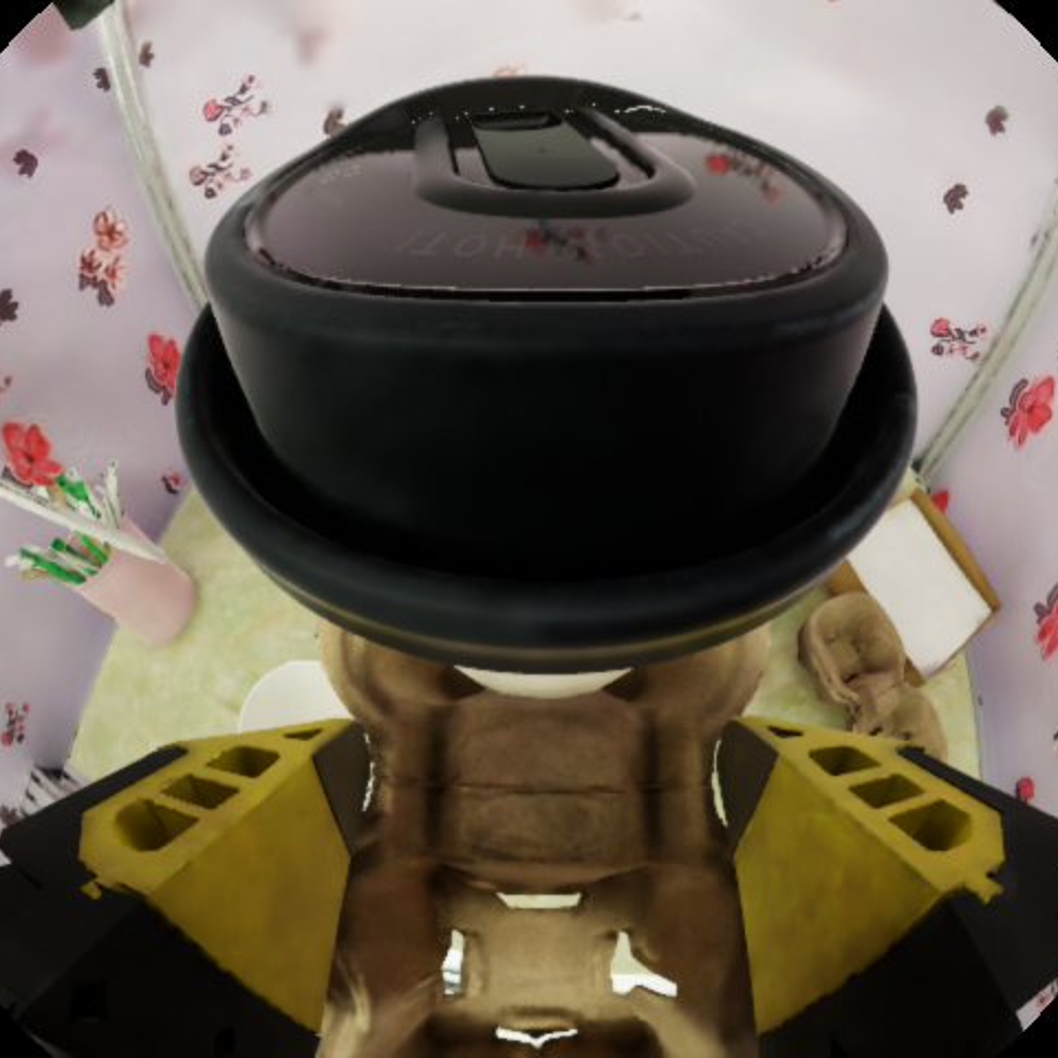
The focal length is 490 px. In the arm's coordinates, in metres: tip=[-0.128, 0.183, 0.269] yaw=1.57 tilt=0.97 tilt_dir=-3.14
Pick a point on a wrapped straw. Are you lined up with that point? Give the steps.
Wrapped straw: pixel (76, 521)
Going straight down, the gripper lands at: (542, 806)
Error right in the picture ≈ -0.215 m
Error up in the picture ≈ 0.074 m
Picture right, in the arm's axes = (cos(yaw), sin(yaw)) = (cos(1.57), sin(1.57)) = (0.001, 1.000)
Picture up, in the arm's axes = (-sin(yaw), cos(yaw)) = (-1.000, 0.001)
Move = error right × picture right + error up × picture up = -0.215 × (0.001, 1.000) + 0.074 × (-1.000, 0.001) = (-0.074, -0.215) m
Goal = tip + move = (-0.128, 0.183) + (-0.074, -0.215) = (-0.202, -0.032) m
Length of the move = √((-0.074)² + (-0.215)²) = 0.227 m
Lined up (within 0.02 m)? 0.227 ≥ 0.02, so no
